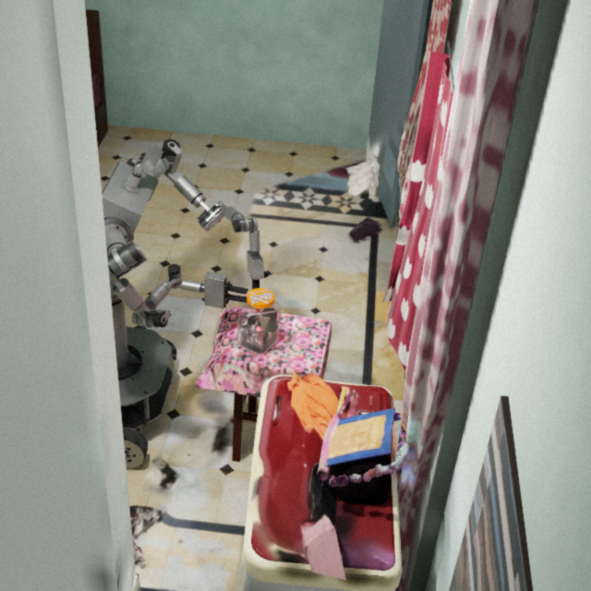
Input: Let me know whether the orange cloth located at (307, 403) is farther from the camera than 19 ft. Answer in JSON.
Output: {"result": false}
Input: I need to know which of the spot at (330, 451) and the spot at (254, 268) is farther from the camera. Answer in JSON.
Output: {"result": "spot at (254, 268)"}
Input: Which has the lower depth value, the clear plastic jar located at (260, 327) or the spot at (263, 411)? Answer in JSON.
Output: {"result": "spot at (263, 411)"}
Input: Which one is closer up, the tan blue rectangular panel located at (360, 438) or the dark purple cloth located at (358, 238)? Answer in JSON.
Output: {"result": "tan blue rectangular panel"}
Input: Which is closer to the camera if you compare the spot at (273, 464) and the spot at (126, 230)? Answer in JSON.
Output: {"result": "spot at (273, 464)"}
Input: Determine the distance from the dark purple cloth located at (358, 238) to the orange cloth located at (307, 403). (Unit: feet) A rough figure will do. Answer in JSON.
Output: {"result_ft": 9}
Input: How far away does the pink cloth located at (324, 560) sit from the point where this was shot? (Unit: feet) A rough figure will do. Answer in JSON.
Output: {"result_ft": 8}
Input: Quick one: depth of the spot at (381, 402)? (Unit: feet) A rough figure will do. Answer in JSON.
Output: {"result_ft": 10}
